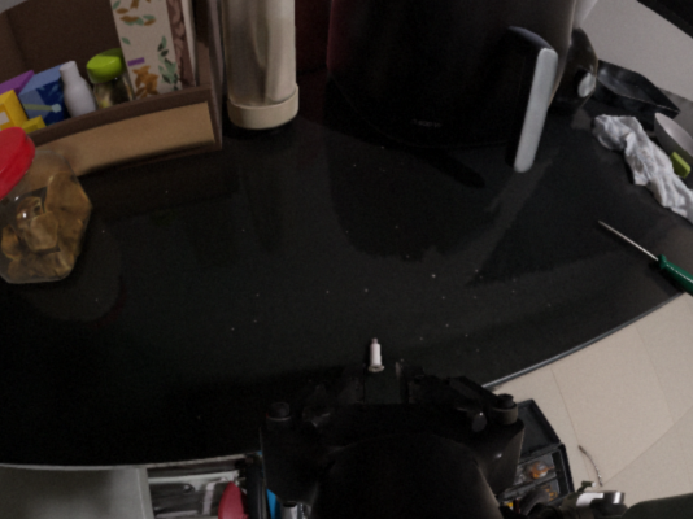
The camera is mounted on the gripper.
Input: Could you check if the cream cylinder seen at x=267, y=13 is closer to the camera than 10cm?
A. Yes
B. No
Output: B
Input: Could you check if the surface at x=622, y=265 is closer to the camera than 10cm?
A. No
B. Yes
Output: A
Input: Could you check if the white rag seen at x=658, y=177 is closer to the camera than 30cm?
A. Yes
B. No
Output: B
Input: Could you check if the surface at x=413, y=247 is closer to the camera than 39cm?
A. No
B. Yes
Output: B
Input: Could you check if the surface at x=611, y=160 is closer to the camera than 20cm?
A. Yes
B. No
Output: B
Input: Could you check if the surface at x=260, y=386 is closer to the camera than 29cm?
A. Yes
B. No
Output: A
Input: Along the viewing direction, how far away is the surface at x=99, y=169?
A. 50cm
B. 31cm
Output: B
